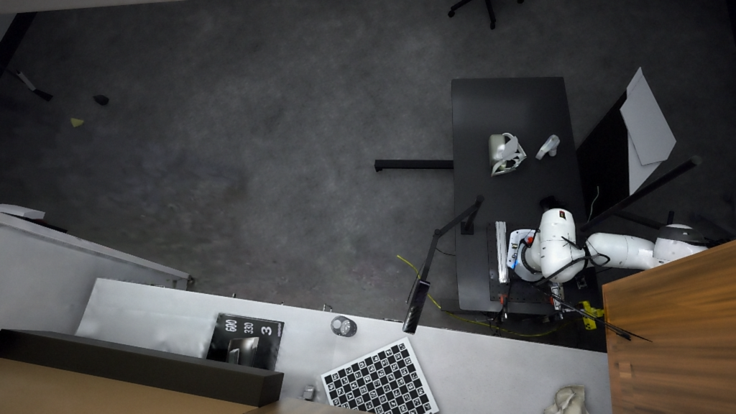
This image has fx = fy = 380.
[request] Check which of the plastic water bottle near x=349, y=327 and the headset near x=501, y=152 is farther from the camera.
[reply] headset
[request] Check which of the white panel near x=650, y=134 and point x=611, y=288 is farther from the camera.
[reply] white panel near x=650, y=134
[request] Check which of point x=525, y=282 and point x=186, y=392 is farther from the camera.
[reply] point x=525, y=282
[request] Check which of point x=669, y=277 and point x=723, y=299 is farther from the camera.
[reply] point x=669, y=277
